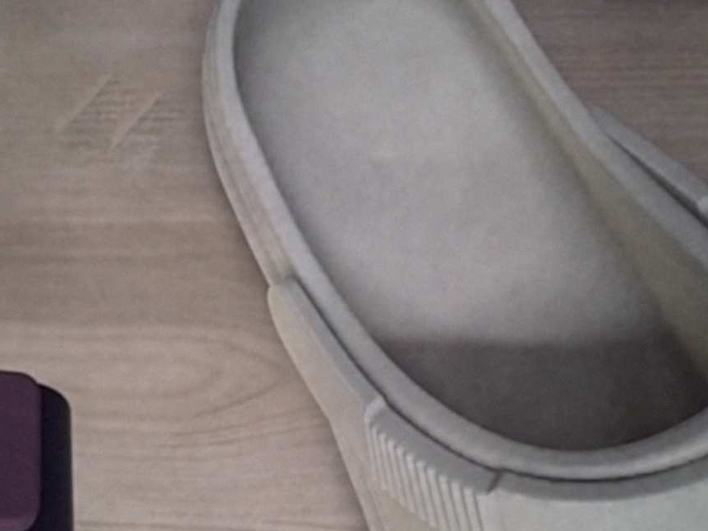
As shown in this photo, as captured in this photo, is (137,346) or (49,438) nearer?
(49,438)

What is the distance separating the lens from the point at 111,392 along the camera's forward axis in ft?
0.731

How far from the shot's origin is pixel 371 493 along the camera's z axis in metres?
0.186

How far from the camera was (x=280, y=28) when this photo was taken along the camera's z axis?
203 millimetres

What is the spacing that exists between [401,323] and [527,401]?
0.129 feet

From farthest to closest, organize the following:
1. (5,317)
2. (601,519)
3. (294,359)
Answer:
1. (5,317)
2. (294,359)
3. (601,519)

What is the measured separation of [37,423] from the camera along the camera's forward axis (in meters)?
0.093

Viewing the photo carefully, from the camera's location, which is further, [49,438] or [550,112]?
[550,112]

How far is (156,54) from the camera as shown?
0.770 ft

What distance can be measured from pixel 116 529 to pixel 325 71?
14.6 centimetres

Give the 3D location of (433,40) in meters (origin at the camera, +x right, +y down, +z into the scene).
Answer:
(0.020, -0.059, 0.204)

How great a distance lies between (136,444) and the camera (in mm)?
221

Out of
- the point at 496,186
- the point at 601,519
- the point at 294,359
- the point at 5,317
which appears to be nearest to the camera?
the point at 601,519

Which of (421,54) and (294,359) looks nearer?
(294,359)

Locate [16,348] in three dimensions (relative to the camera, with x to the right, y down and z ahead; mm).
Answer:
(-103, 25, 223)

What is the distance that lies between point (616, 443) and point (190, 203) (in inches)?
5.45

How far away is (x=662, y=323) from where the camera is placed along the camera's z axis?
0.642ft

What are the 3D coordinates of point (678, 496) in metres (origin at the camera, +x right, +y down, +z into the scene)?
(0.051, 0.037, 0.123)

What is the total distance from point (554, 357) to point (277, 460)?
8.5cm

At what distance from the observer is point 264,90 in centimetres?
20.1

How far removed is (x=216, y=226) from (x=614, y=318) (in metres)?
0.115

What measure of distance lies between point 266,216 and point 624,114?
0.122 m

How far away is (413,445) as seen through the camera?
0.140m
